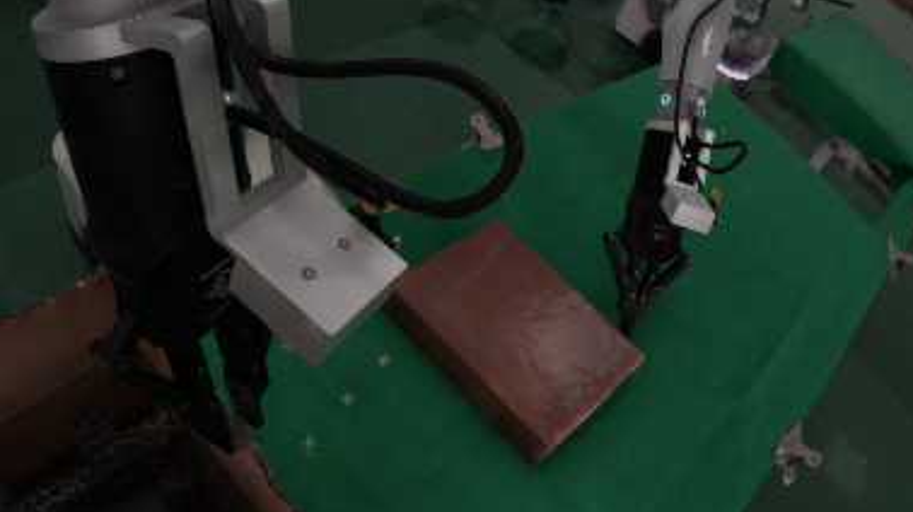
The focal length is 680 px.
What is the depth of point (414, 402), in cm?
70.4
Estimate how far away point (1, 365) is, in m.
0.499
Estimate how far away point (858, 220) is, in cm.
106.9
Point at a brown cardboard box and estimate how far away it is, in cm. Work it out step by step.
Pixel: (493, 320)
Opposite edges: (432, 256), (589, 412)
Span in pixels = sqrt((589 - 432)**2 + (412 - 256)**2) = 221 px
Actual span ~ 24.0 cm
Distance from the camera = focal length * actual span / span in pixels = 680 * 24.0 / 221 = 73.8 cm
